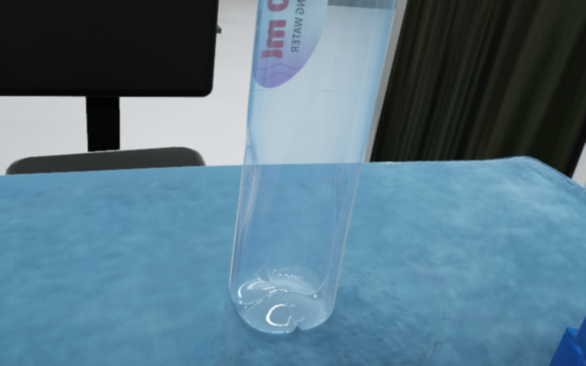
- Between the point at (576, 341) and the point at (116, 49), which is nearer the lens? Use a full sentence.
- Comparing how far the point at (116, 49) and the point at (576, 341) are from the camera, the nearer is the point at (576, 341).
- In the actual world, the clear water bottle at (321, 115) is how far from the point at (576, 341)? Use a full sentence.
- Going straight from the clear water bottle at (321, 115) to the point at (576, 341) covers 17.0 cm.
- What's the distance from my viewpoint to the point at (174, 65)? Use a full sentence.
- Looking through the camera, the point at (174, 65) is about 102.2 cm away.
